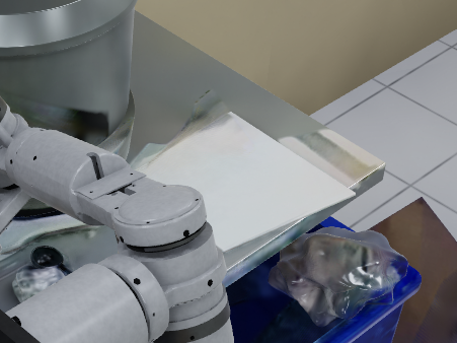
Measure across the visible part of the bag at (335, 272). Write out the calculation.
Real size: about 22.1 cm
Edges: (281, 292), (397, 251)
Size in the image = sqrt((397 - 281)^2 + (292 - 251)^2) = 123 px
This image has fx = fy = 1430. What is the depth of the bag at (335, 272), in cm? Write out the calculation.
Depth = focal length * real size / size in the image = 1430 * 22.1 / 123 = 256.9 cm
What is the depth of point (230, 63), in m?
3.44
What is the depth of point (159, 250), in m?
1.26
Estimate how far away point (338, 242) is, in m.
2.61
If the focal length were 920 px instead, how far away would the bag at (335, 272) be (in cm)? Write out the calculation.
Depth = focal length * real size / size in the image = 920 * 22.1 / 123 = 165.3 cm
